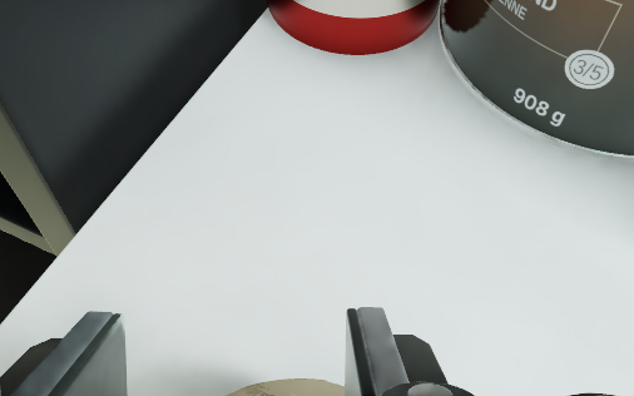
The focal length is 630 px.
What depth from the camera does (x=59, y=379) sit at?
3.35 inches

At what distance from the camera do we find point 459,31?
0.29m

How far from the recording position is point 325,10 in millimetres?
291

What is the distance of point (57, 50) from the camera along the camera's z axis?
223 millimetres

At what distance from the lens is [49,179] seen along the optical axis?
9.58 inches

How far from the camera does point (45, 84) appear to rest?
22.4 cm

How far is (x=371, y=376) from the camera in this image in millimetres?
84

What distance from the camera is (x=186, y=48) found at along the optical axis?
0.30m
